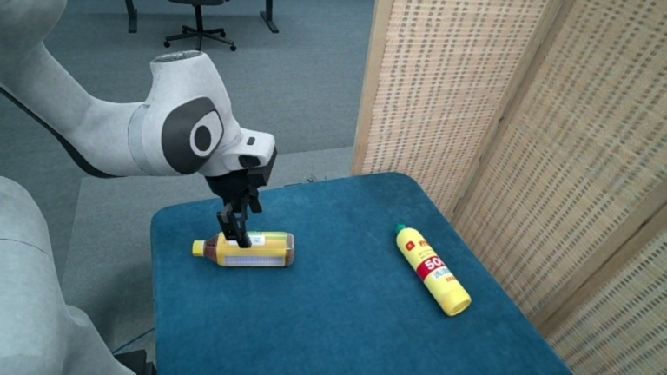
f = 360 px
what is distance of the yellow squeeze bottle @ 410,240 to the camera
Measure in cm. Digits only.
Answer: 81.3
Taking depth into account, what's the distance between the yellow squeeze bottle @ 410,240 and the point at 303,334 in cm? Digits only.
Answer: 30.8
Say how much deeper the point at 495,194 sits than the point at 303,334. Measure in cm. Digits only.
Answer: 53.1
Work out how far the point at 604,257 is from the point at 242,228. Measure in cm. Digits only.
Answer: 83.9
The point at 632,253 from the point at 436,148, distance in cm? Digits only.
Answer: 54.6
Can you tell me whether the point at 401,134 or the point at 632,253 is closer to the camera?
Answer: point at 632,253
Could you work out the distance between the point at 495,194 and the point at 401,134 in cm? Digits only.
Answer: 41.5
